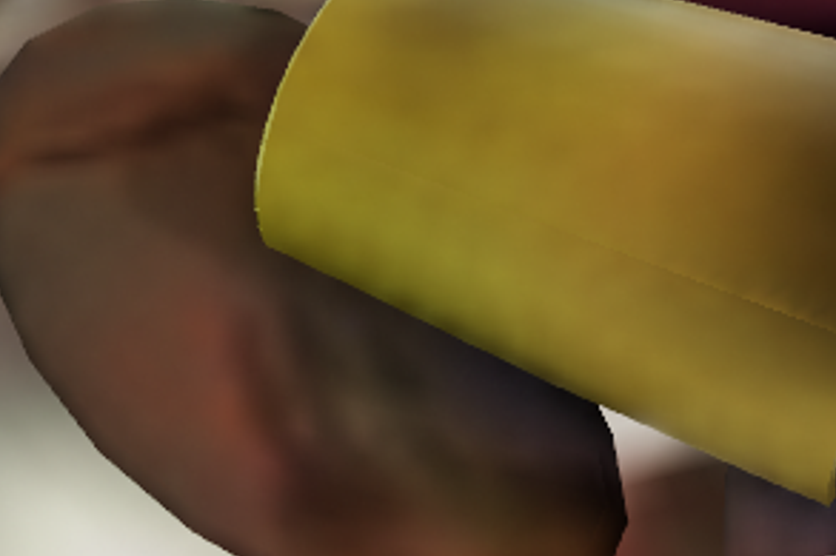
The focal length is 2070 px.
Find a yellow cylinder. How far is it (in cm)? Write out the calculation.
Position in the image: (669, 240)
Endpoints: (550, 381), (710, 9)
Apparent size = sqrt((710 - 550)^2 + (381 - 9)^2) = 405 px
Real size ≈ 4.0 cm
Distance = focal length * real size / apparent size = 2070 * 4.0 / 405 = 20.4 cm
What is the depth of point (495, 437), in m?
0.211
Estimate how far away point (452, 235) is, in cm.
20.6
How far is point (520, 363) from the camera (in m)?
0.214
